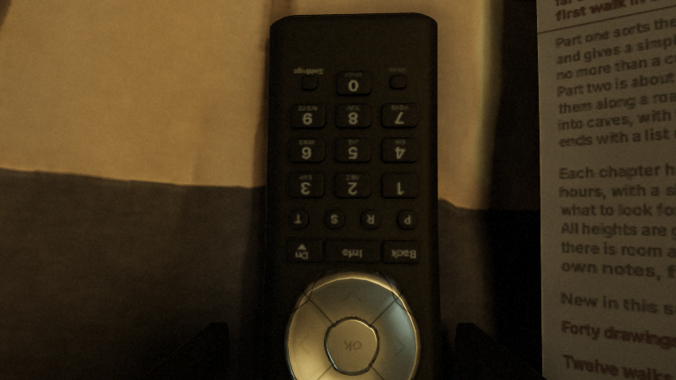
How far is the black remote near x=362, y=246 from where the picture was taken?
10.1 centimeters
If you measured straight from the black remote near x=362, y=246 to point x=5, y=187 with a ruler, what would you get?
9.4 centimeters
Distance of point x=407, y=207 relative to point x=103, y=157?
8.5 centimeters
How much distance separates the camera from point x=252, y=272?
11.7 centimeters
What's the range from the camera to point x=527, y=262?
12.2 centimeters
Could you estimate how far point x=124, y=40 is from the camera?
11.0 centimeters
Camera distance of point x=5, y=187?
10.0 centimeters
